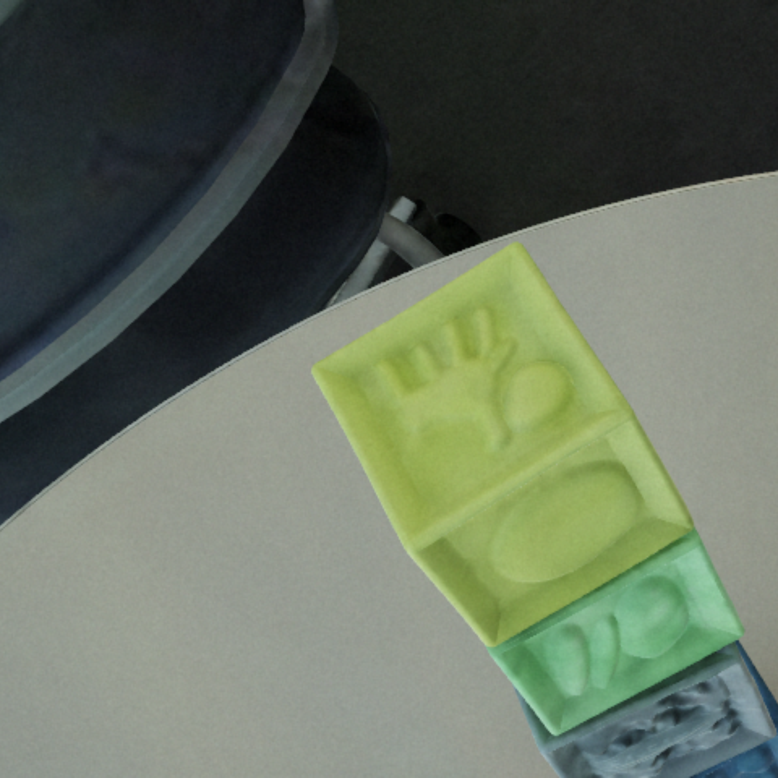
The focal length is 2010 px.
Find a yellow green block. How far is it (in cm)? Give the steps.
Pixel: (530, 491)
Edge pixels: (413, 306), (588, 592)
Size in the image = √((588 - 413)² + (592 - 306)²) = 335 px
Physical size ≈ 7.4 cm
Depth = focal length × physical size / size in the image = 2010 × 7.4 / 335 = 44.4 cm
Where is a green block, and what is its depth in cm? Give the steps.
Pixel: (649, 616)
Edge pixels: (521, 693), (720, 580)
Size in the image = √((720 - 521)² + (693 - 580)²) = 229 px
Physical size ≈ 5.3 cm
Depth = focal length × physical size / size in the image = 2010 × 5.3 / 229 = 46.5 cm
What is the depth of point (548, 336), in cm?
41.8
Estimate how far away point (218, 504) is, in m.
0.750
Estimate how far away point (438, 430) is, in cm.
41.6
